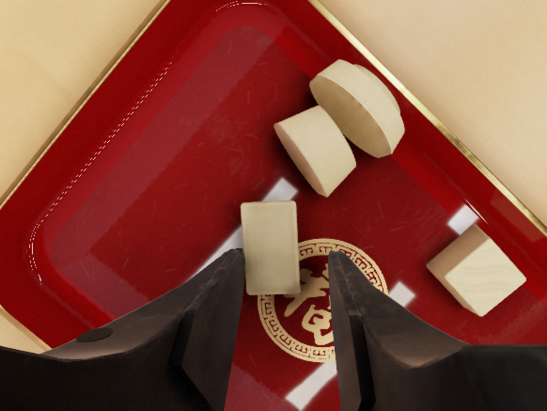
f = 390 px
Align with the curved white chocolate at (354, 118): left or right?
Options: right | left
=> right
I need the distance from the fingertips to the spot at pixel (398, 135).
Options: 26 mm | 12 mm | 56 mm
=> 56 mm
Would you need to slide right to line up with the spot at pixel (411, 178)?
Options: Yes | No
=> Yes
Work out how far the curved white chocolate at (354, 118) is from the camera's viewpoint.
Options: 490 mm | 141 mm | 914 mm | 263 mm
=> 141 mm
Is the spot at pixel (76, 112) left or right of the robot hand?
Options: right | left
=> left
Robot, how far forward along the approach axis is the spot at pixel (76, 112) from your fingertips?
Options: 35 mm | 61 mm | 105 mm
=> 35 mm
